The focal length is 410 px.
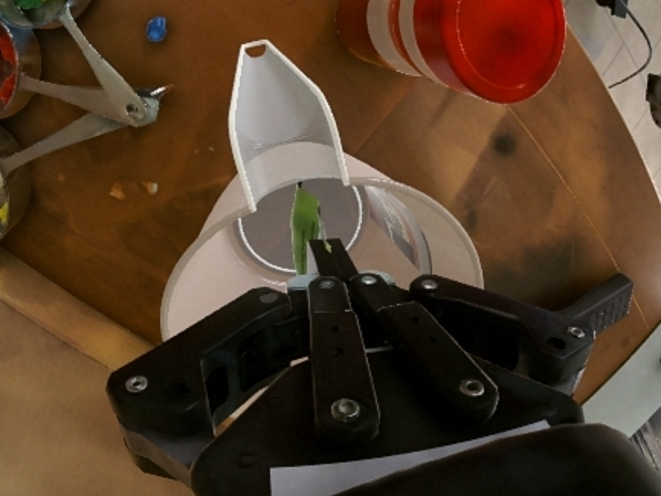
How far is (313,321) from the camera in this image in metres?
0.100

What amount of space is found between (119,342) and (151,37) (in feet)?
0.702

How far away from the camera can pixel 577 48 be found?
24.8 cm

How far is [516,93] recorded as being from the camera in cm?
12.1

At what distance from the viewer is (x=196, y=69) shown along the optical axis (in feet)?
0.705

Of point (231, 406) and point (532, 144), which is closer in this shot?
point (231, 406)

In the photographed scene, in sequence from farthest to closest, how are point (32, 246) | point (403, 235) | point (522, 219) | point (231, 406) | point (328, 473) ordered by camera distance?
point (522, 219), point (32, 246), point (403, 235), point (231, 406), point (328, 473)

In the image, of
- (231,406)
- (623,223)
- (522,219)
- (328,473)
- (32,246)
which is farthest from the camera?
(623,223)

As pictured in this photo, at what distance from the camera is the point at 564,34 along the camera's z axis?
11.3cm

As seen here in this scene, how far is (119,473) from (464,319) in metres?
0.214

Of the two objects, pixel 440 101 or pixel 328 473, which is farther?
pixel 440 101

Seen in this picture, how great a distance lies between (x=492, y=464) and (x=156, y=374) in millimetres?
71

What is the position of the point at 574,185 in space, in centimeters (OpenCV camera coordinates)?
(20.4, -4.7, 30.2)

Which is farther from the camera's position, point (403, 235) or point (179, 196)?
point (179, 196)

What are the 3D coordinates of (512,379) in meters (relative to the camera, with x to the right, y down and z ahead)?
(0.043, 0.031, 0.088)

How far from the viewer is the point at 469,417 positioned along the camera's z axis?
72 millimetres

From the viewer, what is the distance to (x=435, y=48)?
0.114 meters

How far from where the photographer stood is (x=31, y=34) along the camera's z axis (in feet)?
0.574

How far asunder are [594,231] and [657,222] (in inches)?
4.20

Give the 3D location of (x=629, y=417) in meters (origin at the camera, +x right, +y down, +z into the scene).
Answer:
(0.514, 0.294, 0.543)

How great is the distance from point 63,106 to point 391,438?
252mm

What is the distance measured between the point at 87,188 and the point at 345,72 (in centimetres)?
18.1

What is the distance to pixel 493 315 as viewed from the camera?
0.111m
